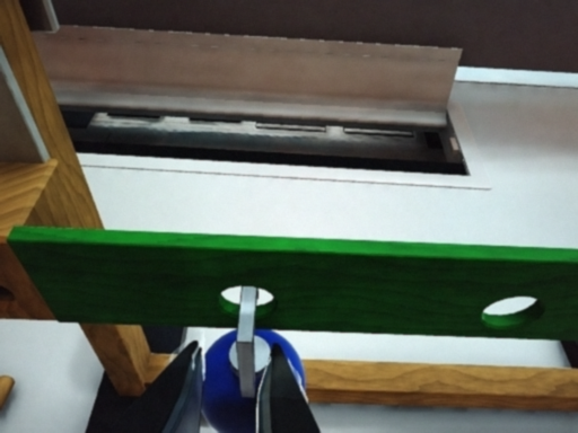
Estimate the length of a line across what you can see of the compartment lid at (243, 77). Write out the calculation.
Real size ≈ 7.2 cm
Opposite edges: (241, 120), (246, 36)
Apparent size = sqrt((246 - 241)^2 + (120 - 36)^2) = 84 px
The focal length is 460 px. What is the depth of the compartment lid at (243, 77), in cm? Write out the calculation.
Distance = focal length * real size / apparent size = 460 * 7.2 / 84 = 39.4 cm
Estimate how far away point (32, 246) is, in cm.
9.1
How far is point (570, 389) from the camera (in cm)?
21.0
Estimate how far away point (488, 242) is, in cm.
30.3
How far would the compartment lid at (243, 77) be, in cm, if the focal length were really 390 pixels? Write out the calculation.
Distance = focal length * real size / apparent size = 390 * 7.2 / 84 = 33.4 cm
